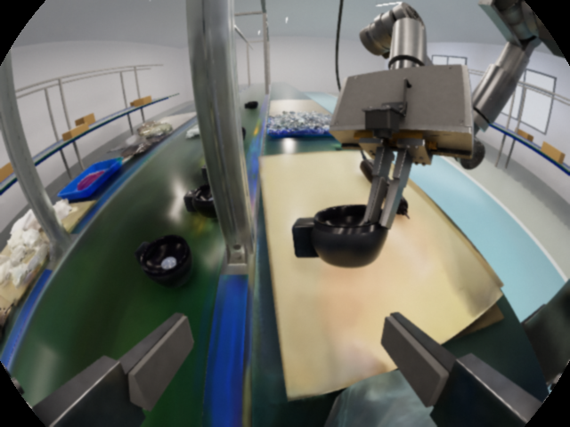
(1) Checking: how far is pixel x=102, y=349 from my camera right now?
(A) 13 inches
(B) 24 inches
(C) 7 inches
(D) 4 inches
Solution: (C) 7 inches
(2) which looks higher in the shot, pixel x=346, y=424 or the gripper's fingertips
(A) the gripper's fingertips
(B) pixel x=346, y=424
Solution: (A) the gripper's fingertips
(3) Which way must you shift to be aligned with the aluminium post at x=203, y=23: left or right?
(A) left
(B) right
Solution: (A) left
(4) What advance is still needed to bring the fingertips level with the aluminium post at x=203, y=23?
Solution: 3 inches.
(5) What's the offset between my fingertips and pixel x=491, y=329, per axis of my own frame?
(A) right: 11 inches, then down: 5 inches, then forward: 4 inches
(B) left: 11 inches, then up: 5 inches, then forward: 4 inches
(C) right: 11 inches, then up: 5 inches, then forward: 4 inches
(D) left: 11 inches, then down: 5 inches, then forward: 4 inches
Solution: (A) right: 11 inches, then down: 5 inches, then forward: 4 inches
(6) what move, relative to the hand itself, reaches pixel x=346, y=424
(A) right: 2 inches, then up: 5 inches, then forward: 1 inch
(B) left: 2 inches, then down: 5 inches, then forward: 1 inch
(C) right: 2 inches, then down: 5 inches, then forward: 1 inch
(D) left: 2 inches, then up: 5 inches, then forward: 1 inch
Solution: (C) right: 2 inches, then down: 5 inches, then forward: 1 inch
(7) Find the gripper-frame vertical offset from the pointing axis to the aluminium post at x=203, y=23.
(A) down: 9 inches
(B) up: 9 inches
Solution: (B) up: 9 inches
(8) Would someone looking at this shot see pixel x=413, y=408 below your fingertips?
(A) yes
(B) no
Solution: (A) yes
